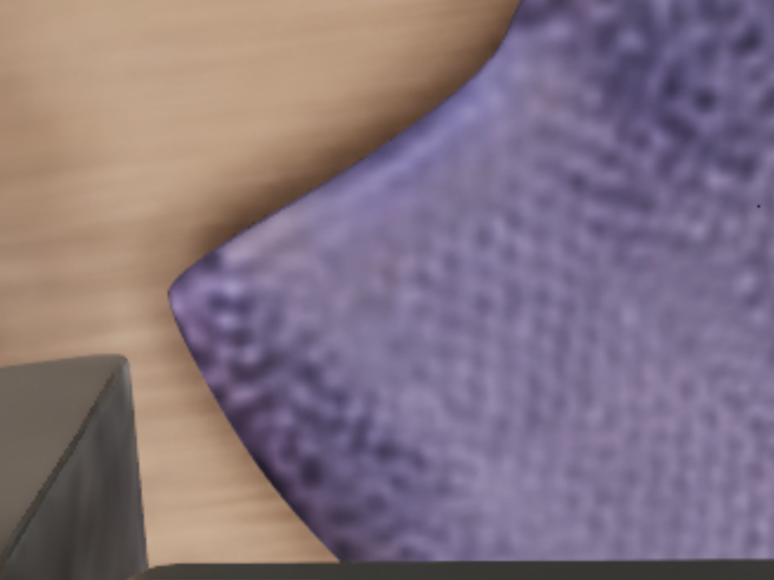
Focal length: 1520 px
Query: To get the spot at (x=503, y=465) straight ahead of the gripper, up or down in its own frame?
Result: Down.
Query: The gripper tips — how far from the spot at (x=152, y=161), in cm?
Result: Approx. 10.3 cm.
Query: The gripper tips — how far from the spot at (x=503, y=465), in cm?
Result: Approx. 9.5 cm.
